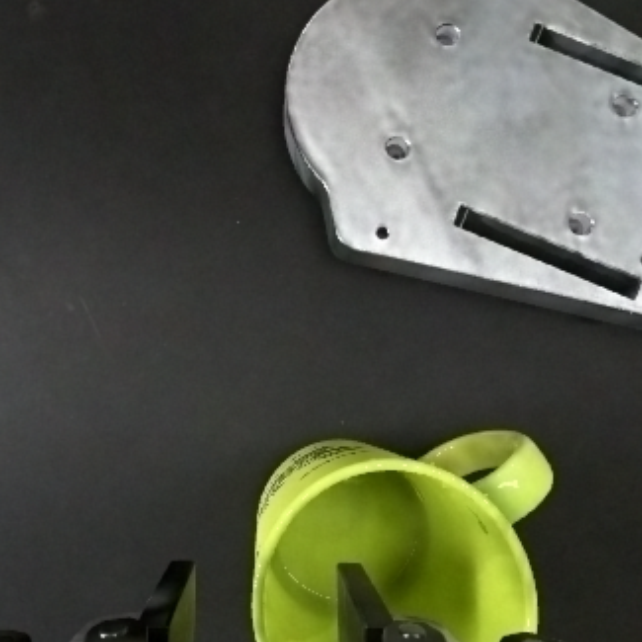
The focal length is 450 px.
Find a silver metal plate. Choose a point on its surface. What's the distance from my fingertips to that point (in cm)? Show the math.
Where the fingertips would meet: pixel (265, 599), depth ≈ 12.7 cm
Silver metal plate: pixel (613, 159), depth ≈ 23.4 cm
Ahead = object depth − fingertip depth = 23.4 − 12.7 = 10.7 cm
Right of the fingertips ≈ 17.9 cm
Down from the fingertips ≈ -16.8 cm
Total distance = √(ahead² + right² + down²) = √(10.7² + 17.9² + (-16.8)²) = 26.8 cm
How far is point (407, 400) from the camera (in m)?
0.238
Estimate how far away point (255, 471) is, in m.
0.233
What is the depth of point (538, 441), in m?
0.236
